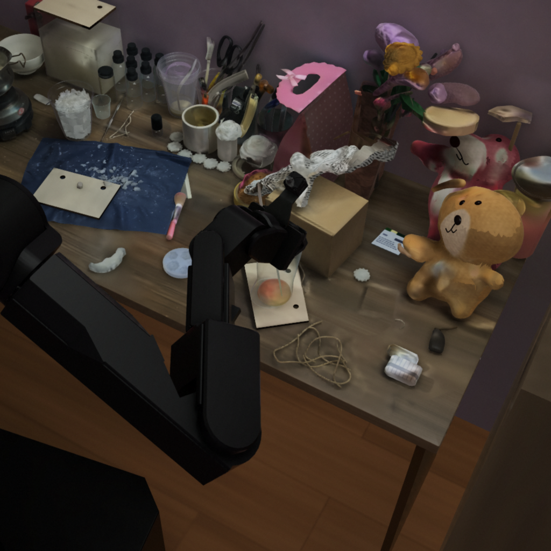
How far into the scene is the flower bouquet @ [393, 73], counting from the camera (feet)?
About 4.5 feet.
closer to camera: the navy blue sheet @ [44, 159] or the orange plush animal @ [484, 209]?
The orange plush animal.
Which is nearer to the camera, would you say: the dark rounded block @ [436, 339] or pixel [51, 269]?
Pixel [51, 269].
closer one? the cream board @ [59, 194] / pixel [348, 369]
Pixel [348, 369].
